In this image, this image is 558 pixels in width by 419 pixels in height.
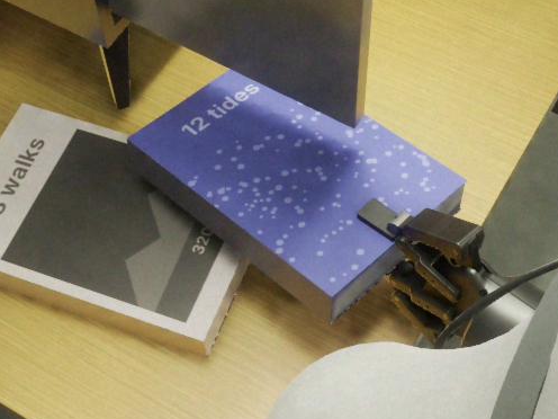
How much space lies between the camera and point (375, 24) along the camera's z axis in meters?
1.048

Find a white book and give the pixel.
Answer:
[182,283]

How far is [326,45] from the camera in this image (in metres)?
0.748

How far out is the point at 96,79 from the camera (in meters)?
1.022

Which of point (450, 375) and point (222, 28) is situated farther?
point (222, 28)

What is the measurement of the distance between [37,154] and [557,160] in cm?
117.0

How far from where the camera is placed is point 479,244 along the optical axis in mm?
739

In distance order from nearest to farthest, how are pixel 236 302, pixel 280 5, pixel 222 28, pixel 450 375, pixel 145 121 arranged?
pixel 450 375 → pixel 280 5 → pixel 222 28 → pixel 236 302 → pixel 145 121

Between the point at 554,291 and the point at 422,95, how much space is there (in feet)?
2.227

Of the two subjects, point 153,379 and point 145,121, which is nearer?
point 153,379

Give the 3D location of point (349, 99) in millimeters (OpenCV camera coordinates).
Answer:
(55, -86, 785)

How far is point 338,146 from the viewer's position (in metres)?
0.854

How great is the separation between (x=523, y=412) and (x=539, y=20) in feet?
2.573

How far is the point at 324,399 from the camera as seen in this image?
414 mm

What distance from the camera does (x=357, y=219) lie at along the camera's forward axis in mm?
801

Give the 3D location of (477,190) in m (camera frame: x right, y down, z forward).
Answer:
(0.185, -0.017, 0.936)

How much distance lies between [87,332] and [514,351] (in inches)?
22.89

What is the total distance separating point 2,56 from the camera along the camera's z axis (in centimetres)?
104.3
